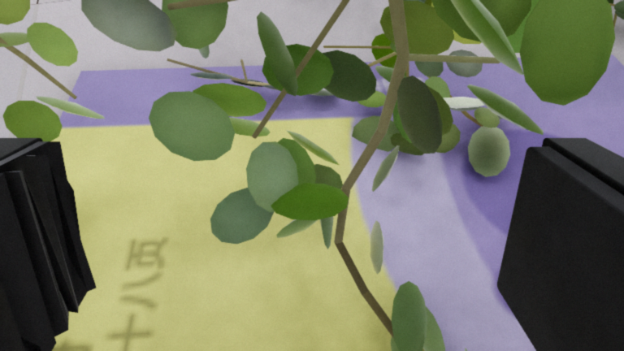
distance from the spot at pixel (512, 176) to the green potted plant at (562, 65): 116 millimeters
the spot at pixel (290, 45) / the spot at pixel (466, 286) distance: 91 millimeters
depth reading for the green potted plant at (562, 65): 47 millimeters
